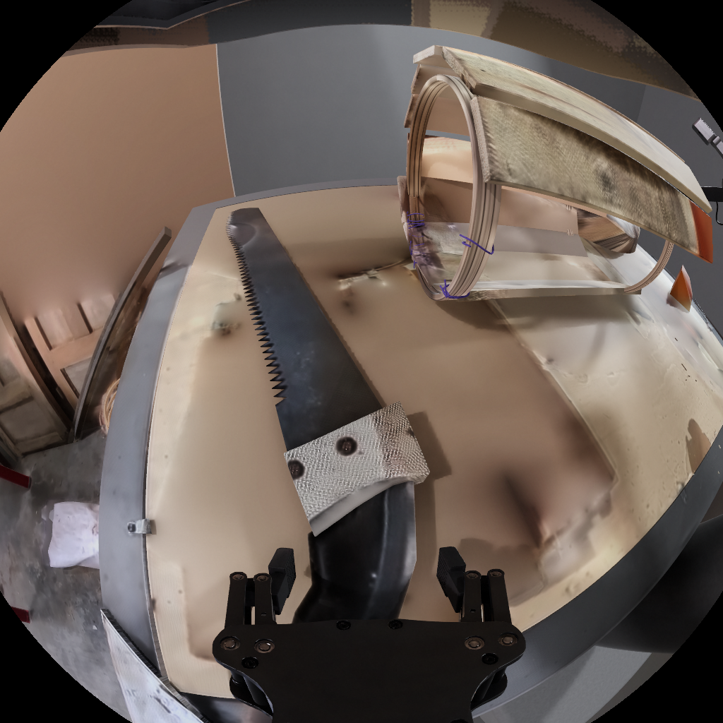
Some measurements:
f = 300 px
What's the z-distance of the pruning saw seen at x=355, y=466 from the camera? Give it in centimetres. Roughly 14.3 centimetres.
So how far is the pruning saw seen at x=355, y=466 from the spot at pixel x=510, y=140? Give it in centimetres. roughly 18.5 centimetres
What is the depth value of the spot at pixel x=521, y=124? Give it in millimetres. 101 millimetres from the camera.
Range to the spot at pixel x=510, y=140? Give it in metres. Close to 0.105 metres.
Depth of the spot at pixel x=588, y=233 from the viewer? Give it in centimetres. Close to 37.8 centimetres.
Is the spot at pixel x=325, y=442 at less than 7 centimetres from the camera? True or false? false
